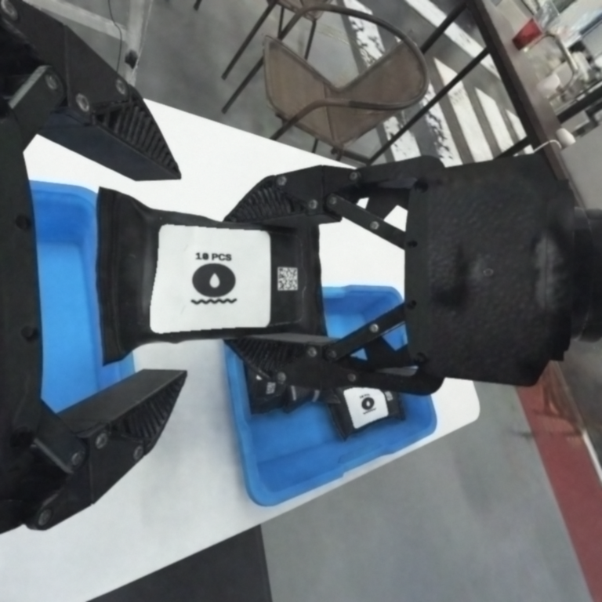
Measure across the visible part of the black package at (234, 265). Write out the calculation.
Real size: about 12.8 cm
Opposite edges: (95, 276), (320, 259)
Size in the image = sqrt((320 - 95)^2 + (276 - 259)^2) = 226 px
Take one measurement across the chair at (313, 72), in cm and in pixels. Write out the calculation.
Real size: about 59.1 cm
Opposite edges: (262, 45), (394, 115)
Size in the image = sqrt((394 - 262)^2 + (115 - 45)^2) = 149 px
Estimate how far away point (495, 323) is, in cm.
10.9
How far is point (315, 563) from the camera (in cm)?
112.9
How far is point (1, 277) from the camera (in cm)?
6.2
